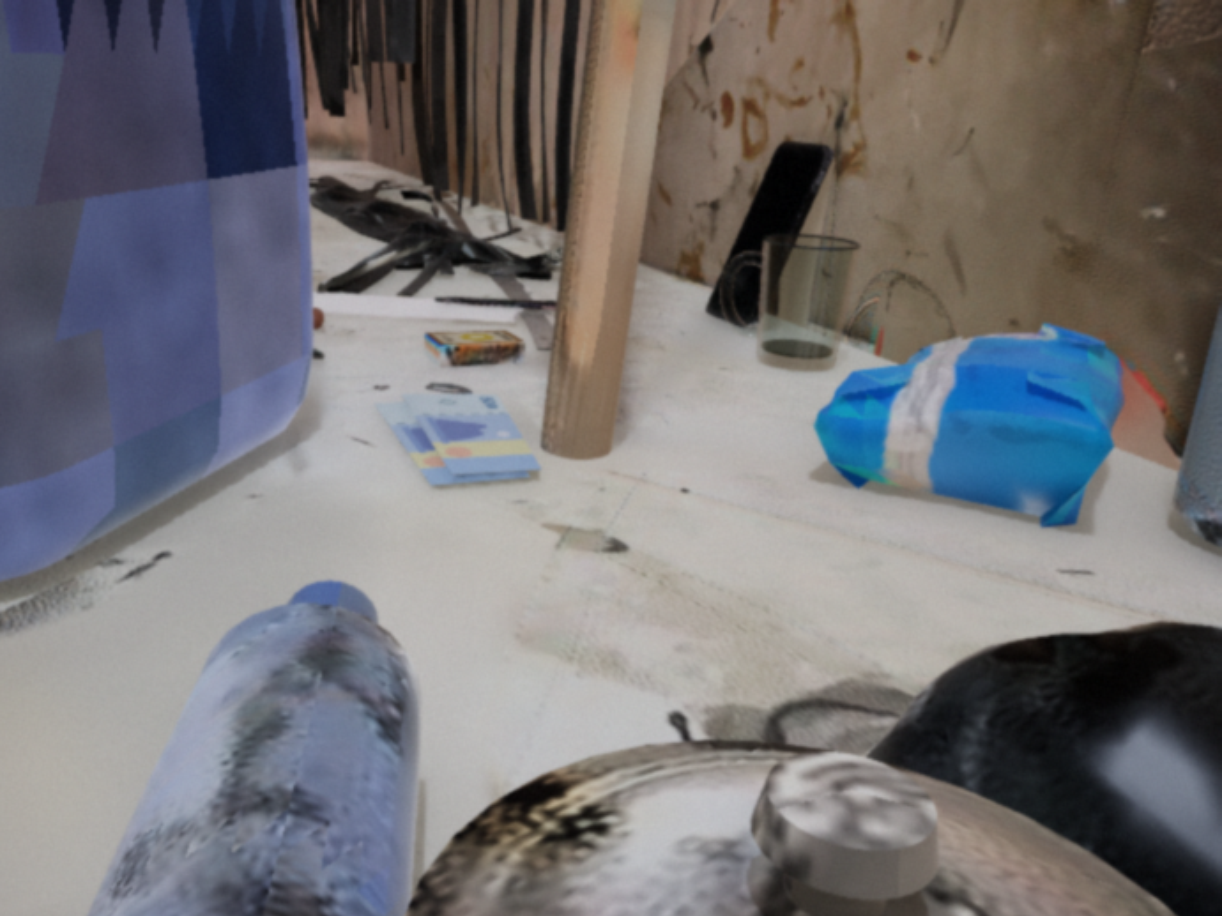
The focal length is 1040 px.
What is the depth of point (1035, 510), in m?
0.494
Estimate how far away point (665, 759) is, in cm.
14.8
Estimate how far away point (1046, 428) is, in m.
0.460
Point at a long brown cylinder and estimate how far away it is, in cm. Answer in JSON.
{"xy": [618, 138], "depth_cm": 48.3}
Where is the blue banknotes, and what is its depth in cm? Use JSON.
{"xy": [481, 442], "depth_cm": 54.2}
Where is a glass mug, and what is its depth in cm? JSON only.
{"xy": [817, 292], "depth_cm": 70.6}
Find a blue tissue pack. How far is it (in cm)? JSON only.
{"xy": [984, 446], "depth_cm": 47.9}
